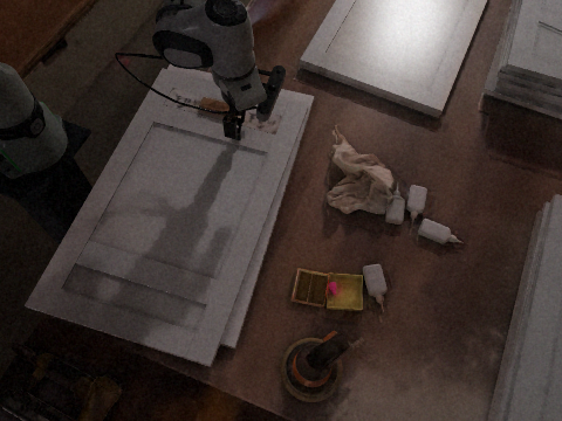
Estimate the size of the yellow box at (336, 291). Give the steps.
Actual size: about 14.5 cm
Edges: (293, 286), (362, 294)
Size in pixels = sqrt((362 - 293)^2 + (294 - 286)^2) = 69 px
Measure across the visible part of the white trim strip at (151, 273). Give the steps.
Actual size: about 28.6 cm
Edges: (82, 252), (212, 292)
Size in pixels = sqrt((212 - 82)^2 + (292 - 252)^2) = 136 px
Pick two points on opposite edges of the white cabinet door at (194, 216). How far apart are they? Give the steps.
Actual size: about 39.1 cm
Edges: (97, 180), (258, 240)
Size in pixels = sqrt((258 - 97)^2 + (240 - 180)^2) = 172 px
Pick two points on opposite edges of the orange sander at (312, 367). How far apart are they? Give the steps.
Actual size: about 14.4 cm
Edges: (295, 397), (334, 331)
Size in pixels = sqrt((334 - 295)^2 + (397 - 331)^2) = 77 px
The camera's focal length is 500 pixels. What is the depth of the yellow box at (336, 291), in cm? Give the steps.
Distance from the camera = focal length * actual size / size in pixels = 500 * 14.5 / 69 = 105.1 cm
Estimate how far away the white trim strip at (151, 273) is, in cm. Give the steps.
Distance from the camera = focal length * actual size / size in pixels = 500 * 28.6 / 136 = 105.1 cm
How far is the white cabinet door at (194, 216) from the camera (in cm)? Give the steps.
Distance from the camera = focal length * actual size / size in pixels = 500 * 39.1 / 172 = 113.7 cm
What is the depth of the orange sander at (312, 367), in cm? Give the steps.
Distance from the camera = focal length * actual size / size in pixels = 500 * 14.4 / 77 = 93.5 cm
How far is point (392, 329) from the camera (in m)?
1.018
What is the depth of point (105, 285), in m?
1.012
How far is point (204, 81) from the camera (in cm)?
126.4
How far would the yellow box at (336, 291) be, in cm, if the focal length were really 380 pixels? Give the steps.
Distance from the camera = focal length * actual size / size in pixels = 380 * 14.5 / 69 = 79.9 cm
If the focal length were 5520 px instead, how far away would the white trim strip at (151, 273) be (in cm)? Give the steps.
Distance from the camera = focal length * actual size / size in pixels = 5520 * 28.6 / 136 = 1160.8 cm
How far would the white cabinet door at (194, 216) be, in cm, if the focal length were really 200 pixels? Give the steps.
Distance from the camera = focal length * actual size / size in pixels = 200 * 39.1 / 172 = 45.5 cm
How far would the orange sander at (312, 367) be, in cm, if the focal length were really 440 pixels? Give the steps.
Distance from the camera = focal length * actual size / size in pixels = 440 * 14.4 / 77 = 82.3 cm
